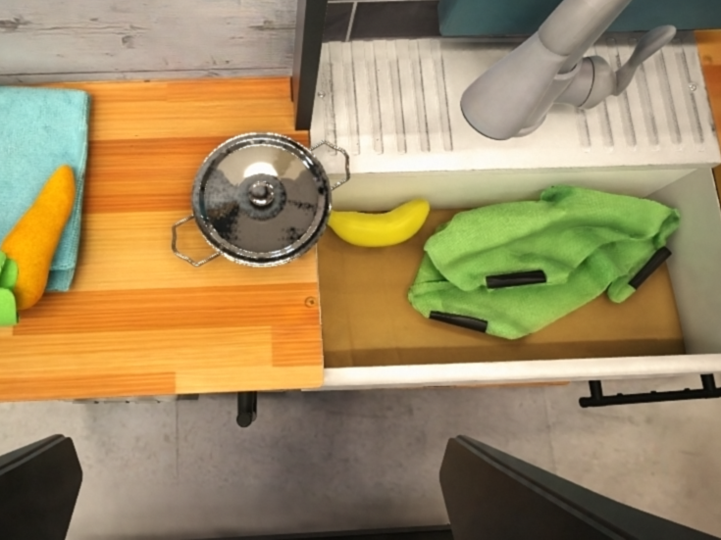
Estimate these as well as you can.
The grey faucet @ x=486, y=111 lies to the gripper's right.
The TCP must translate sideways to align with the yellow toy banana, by 9.1 cm to the right.
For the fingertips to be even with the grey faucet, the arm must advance 23.7 cm.
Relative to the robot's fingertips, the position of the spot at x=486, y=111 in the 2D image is higher.
